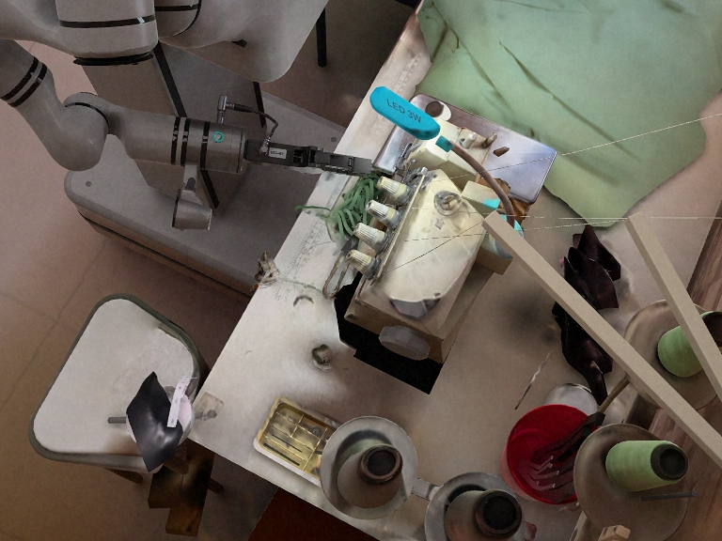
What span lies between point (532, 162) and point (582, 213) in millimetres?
135

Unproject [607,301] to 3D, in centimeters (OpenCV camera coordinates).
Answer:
(34.0, 4.2, 115.8)

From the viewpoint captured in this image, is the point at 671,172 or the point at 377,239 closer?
the point at 377,239

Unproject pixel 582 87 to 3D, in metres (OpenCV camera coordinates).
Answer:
(0.332, -0.274, 1.258)

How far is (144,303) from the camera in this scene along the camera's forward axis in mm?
1224

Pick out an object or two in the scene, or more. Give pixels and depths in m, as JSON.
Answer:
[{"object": "light green thread cone", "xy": [663, 470], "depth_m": 0.751}, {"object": "cream thread stand", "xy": [669, 503], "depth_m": 0.845}, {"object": "large olive thread cone", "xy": [378, 484], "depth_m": 0.852}]

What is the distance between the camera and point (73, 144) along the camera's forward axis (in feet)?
3.015

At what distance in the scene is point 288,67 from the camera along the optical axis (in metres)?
1.029

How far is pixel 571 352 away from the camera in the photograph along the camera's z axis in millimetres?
1128

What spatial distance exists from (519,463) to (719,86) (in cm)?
65.7

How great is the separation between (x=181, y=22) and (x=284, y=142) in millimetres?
942

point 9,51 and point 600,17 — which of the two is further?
point 600,17

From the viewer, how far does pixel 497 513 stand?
843 millimetres

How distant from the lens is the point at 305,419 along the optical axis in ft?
3.684

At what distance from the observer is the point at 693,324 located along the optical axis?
1.522 feet

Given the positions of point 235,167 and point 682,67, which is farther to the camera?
point 682,67

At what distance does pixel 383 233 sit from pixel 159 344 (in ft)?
1.300

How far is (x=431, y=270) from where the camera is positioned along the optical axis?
0.979 m
